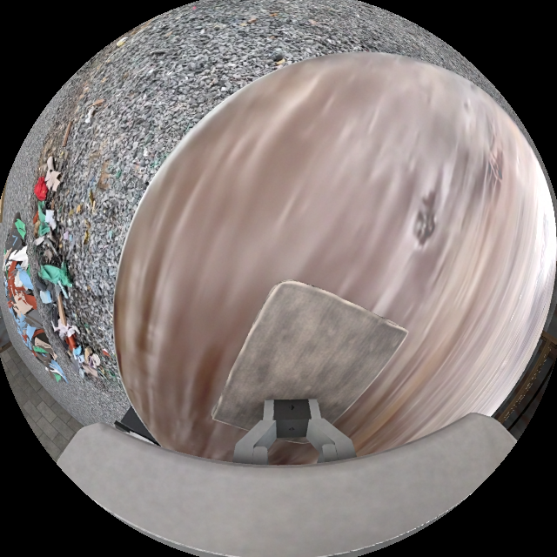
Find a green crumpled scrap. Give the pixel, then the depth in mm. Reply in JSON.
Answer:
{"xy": [54, 272], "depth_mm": 624}

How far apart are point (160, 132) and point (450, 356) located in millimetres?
909

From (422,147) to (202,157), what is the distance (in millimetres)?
105

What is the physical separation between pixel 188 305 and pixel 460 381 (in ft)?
0.71

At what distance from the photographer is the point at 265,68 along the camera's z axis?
17.11 inches

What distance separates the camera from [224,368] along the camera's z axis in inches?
3.81

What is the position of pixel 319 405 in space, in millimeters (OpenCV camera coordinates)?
(24, 75, 100)

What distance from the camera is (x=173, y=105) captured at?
18.53 inches

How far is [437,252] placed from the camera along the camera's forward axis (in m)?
0.08

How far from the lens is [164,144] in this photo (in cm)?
51.9

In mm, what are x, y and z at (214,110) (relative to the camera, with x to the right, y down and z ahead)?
(-29, -77, 65)

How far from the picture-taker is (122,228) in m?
0.61

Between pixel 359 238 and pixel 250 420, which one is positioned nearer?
pixel 359 238

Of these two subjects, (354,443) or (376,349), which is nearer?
(376,349)

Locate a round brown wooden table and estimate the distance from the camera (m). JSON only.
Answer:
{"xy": [399, 179], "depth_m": 0.071}

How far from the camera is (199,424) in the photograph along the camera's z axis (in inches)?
4.46

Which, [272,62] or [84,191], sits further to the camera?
[84,191]

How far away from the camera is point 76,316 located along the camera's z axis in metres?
0.75

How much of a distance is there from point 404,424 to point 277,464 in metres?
0.12
